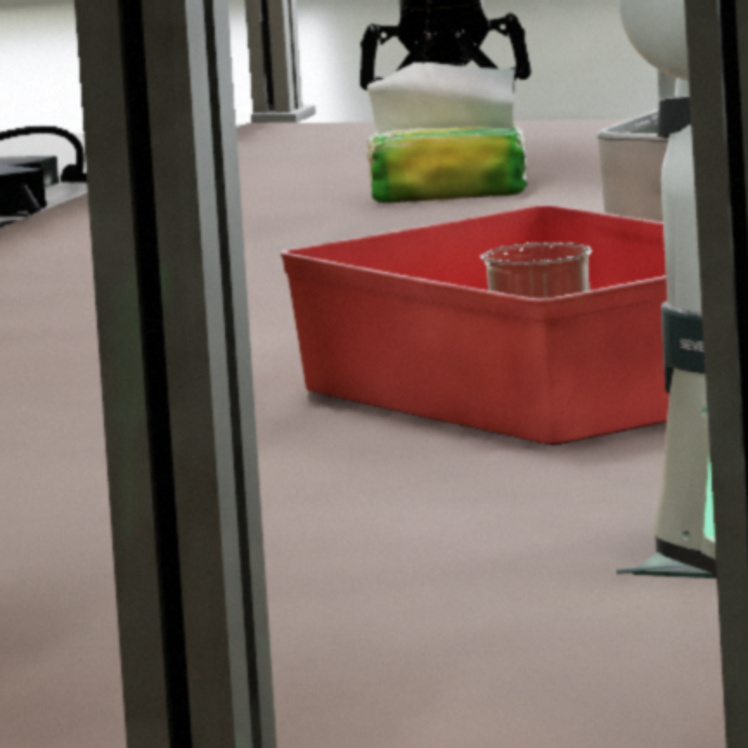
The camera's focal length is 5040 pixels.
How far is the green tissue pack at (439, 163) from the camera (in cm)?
440.2
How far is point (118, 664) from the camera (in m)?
2.868
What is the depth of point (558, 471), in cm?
330.1
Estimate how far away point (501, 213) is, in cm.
370.6
